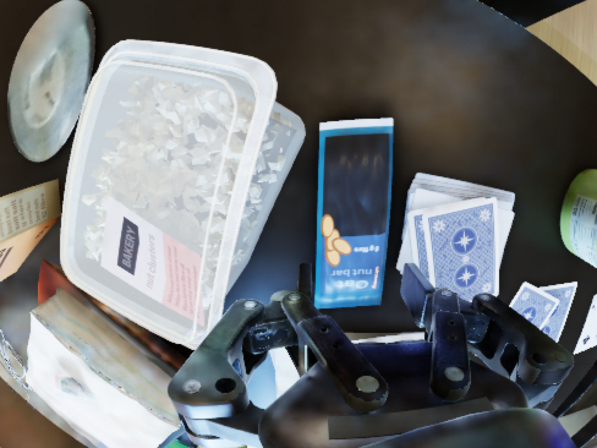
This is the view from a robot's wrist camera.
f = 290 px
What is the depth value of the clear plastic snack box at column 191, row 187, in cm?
~13.4 cm
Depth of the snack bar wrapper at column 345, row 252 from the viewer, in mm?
~195 mm
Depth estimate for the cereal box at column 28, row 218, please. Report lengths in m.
~0.192 m
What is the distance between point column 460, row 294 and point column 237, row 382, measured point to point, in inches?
~7.7 in
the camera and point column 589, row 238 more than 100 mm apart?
yep
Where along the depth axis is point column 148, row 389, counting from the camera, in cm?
~20.7 cm
